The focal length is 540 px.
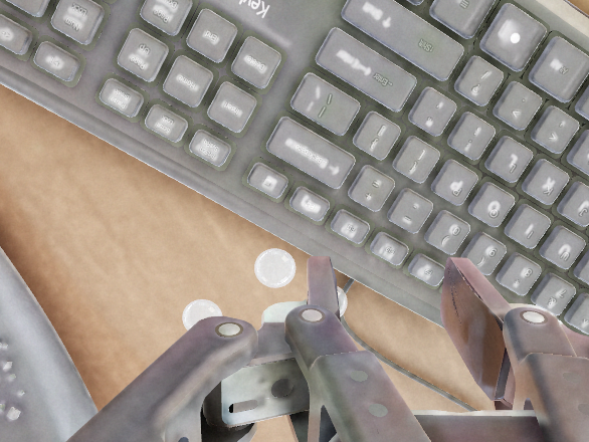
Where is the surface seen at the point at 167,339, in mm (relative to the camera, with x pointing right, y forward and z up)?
(-63, 267, -58)

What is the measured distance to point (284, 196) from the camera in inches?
8.71

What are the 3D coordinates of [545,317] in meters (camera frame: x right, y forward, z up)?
(0.057, 0.122, -0.022)

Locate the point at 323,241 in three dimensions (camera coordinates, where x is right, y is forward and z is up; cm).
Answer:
(1.2, 22.7, -0.9)

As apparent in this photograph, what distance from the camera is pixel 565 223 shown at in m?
0.230

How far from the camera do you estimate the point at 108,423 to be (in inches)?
3.39

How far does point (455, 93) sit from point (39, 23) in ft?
0.527

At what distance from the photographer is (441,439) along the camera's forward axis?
3.44 inches

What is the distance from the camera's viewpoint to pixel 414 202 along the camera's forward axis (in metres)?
0.222

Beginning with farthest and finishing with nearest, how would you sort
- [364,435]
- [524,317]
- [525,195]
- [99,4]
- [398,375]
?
1. [398,375]
2. [525,195]
3. [99,4]
4. [524,317]
5. [364,435]

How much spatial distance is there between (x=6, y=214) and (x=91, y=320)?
0.063 m

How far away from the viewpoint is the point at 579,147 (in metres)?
0.219

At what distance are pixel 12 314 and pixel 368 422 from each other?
21.5 centimetres

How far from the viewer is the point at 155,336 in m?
0.267

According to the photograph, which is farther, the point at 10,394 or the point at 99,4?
the point at 10,394

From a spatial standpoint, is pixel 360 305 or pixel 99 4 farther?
pixel 360 305

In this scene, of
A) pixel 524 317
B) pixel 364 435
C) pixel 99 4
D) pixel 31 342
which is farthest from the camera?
pixel 31 342

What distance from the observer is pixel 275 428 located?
0.931 feet

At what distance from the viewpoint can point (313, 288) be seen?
0.141 meters

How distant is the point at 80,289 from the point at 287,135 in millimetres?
128

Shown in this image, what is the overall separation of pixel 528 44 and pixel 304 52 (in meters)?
0.086

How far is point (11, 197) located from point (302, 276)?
0.137m

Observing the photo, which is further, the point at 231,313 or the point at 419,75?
the point at 231,313
